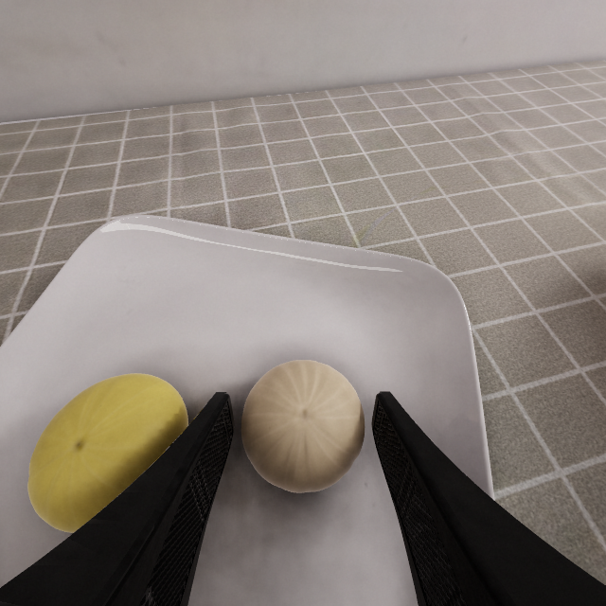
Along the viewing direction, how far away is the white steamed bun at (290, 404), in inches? 3 inches
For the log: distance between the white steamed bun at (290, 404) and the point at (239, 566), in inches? 3 inches
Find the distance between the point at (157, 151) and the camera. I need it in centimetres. 24 centimetres
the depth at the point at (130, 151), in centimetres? 24 centimetres
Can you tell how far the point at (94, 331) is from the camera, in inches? 6 inches
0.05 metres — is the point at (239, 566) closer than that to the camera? no
